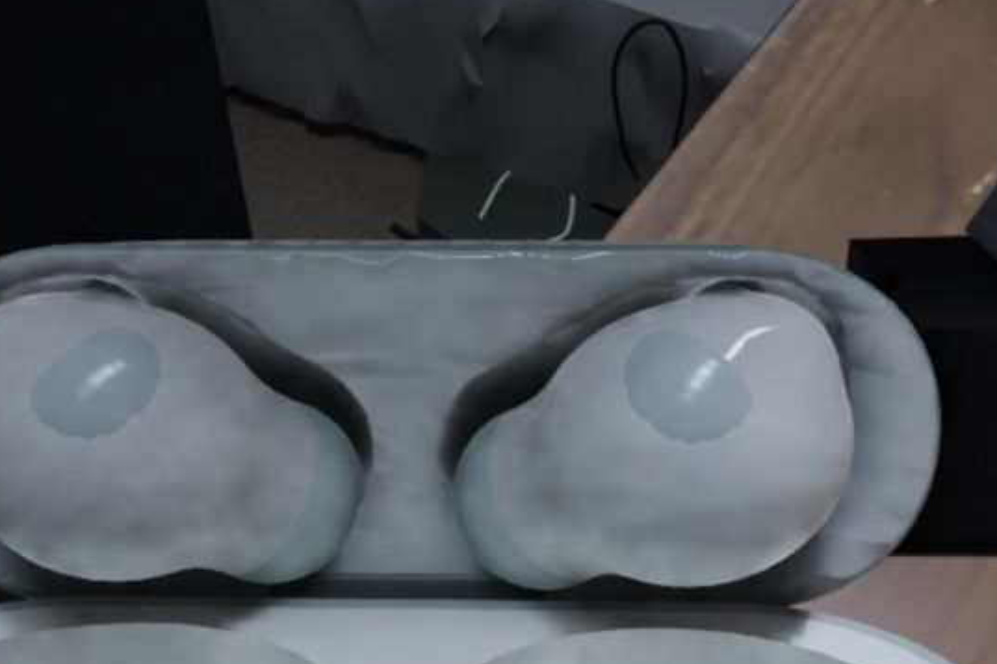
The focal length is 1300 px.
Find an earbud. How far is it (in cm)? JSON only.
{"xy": [271, 486], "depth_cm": 7.0}
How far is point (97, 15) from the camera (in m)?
0.457
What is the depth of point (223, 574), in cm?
7.6
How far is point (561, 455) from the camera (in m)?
0.066
